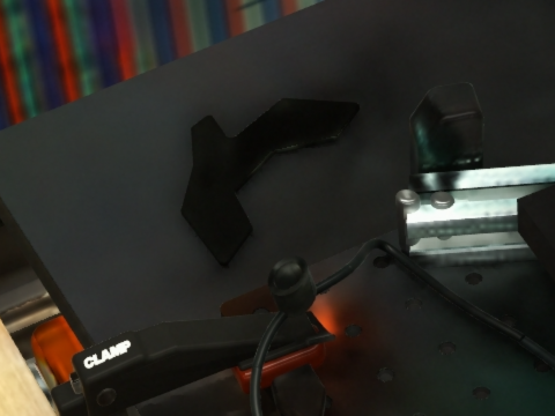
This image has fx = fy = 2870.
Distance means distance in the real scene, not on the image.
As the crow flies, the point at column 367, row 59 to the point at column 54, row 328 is 90 cm.
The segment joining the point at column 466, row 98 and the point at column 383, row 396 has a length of 12 cm.
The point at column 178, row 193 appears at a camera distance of 113 cm.
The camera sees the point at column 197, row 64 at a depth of 118 cm.
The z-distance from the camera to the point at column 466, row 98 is 107 cm.
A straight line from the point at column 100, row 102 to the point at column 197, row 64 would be 4 cm long.
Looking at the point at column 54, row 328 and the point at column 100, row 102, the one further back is the point at column 54, row 328.
